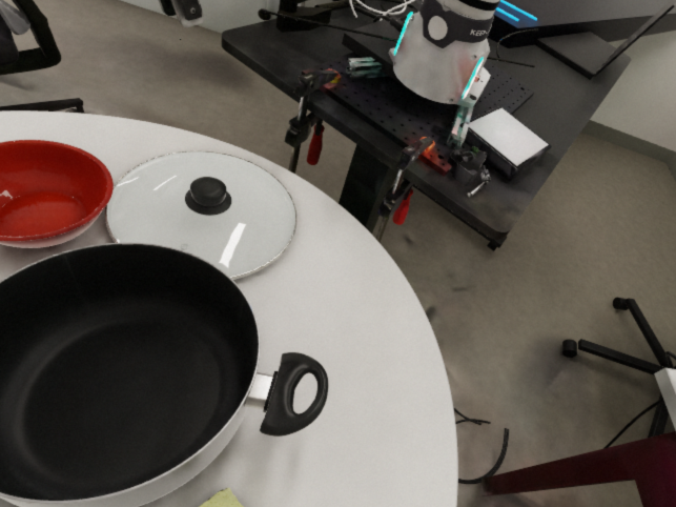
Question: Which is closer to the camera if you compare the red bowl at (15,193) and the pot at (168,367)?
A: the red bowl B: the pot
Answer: B

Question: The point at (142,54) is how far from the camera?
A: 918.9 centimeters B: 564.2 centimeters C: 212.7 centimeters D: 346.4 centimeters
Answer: C

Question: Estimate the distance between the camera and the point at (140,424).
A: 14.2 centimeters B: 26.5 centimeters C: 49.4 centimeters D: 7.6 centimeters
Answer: C

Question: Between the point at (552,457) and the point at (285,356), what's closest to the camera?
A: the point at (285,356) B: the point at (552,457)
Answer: A

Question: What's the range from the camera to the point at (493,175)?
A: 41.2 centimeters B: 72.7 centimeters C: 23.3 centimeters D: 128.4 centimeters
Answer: B

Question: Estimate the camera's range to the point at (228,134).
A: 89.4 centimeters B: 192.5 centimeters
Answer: B

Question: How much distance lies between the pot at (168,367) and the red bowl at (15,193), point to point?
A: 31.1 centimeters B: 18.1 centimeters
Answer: A

